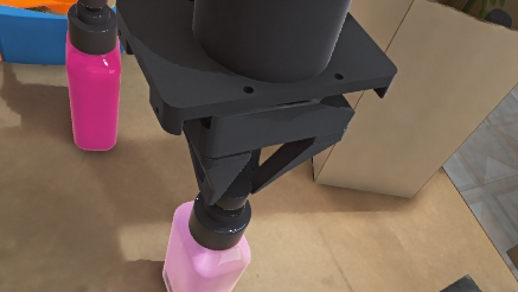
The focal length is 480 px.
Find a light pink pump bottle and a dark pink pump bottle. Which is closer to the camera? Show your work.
Light pink pump bottle: pixel (186, 261), depth ≈ 30.4 cm
Dark pink pump bottle: pixel (83, 75), depth ≈ 36.6 cm
Compare the depths: 30.4 < 36.6
Closer: light pink pump bottle
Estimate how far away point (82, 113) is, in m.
0.401
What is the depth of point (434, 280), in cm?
49.6
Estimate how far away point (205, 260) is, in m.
0.293
